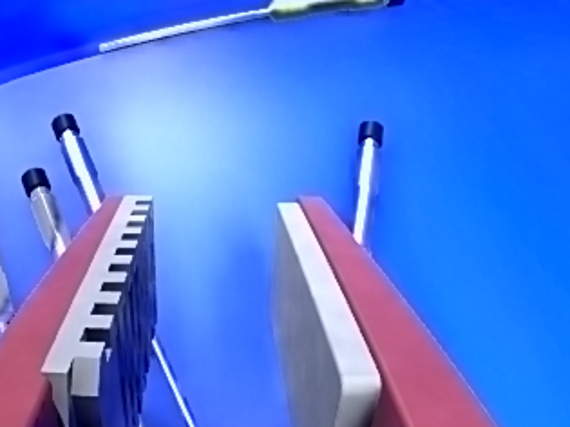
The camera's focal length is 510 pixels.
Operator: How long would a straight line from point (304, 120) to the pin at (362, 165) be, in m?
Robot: 0.019 m
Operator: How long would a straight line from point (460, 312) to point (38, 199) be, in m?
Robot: 0.093 m
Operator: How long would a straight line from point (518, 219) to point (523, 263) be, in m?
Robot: 0.011 m
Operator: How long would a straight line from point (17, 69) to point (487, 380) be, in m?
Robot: 0.137 m
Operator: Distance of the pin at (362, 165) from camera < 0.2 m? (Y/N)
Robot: Y
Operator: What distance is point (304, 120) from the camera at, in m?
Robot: 0.121 m
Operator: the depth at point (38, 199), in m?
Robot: 0.096 m
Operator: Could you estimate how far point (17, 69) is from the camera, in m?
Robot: 0.117 m
